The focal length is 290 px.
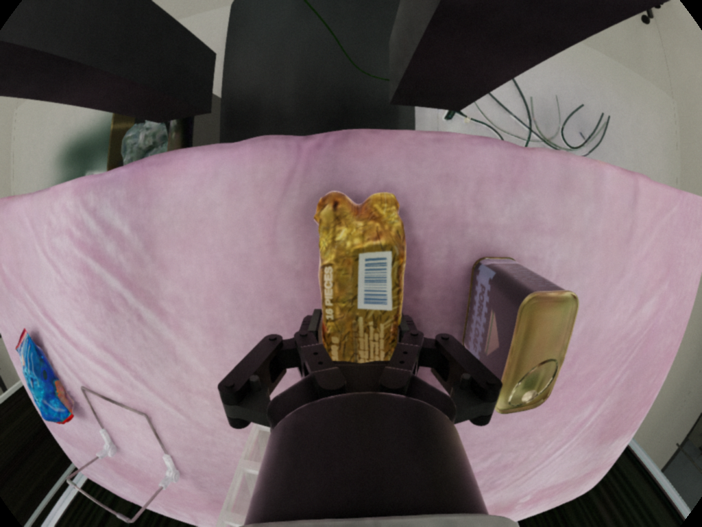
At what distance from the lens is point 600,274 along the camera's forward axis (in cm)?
23.3

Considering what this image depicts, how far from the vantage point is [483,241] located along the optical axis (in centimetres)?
22.5

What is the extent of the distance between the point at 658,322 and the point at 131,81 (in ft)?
2.70

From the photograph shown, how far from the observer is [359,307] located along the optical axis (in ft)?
0.58

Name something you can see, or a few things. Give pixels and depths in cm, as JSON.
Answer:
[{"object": "blue snack bag", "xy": [57, 412], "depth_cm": 25.7}, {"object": "metal wire stand", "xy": [172, 476], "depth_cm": 30.6}, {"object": "luncheon meat can", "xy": [505, 332], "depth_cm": 16.5}, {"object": "gold biscuit packet", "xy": [379, 245], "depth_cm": 16.6}]

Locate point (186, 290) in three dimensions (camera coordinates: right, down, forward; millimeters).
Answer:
(-153, 25, 239)

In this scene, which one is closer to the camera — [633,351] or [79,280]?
[79,280]

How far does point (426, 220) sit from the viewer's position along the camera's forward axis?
0.726ft

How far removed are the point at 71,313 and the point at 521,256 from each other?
1.723ft

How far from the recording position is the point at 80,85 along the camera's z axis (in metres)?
0.20

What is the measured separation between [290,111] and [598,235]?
0.76m

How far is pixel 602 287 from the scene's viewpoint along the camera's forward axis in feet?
0.78

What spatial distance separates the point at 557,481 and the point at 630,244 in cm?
46.8

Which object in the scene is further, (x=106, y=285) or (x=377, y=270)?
(x=106, y=285)

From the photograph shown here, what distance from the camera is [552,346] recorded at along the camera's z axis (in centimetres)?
15.5

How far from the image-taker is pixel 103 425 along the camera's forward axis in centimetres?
31.0

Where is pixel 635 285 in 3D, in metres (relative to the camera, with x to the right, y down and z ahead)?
(0.353, 0.028, 0.237)
